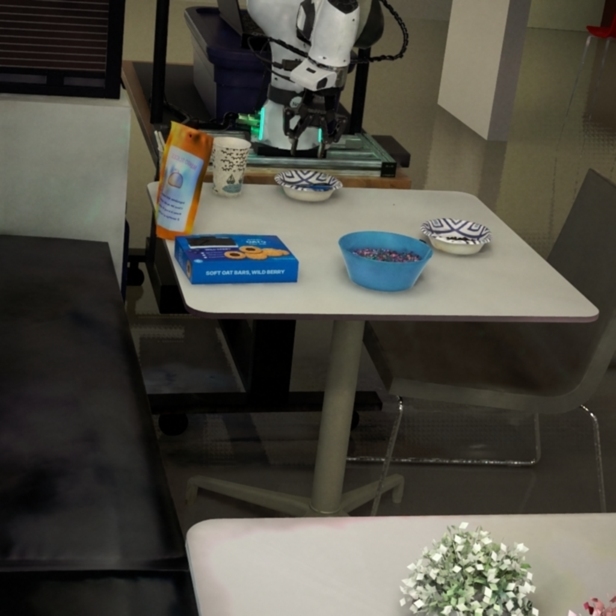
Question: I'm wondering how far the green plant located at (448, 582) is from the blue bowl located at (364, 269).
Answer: I'd say 104 centimetres.

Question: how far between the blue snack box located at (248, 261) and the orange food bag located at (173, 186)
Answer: Looks like 28 centimetres.

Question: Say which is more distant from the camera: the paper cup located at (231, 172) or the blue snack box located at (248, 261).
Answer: The more distant is the paper cup.

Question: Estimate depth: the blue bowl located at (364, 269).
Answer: About 233 centimetres from the camera.

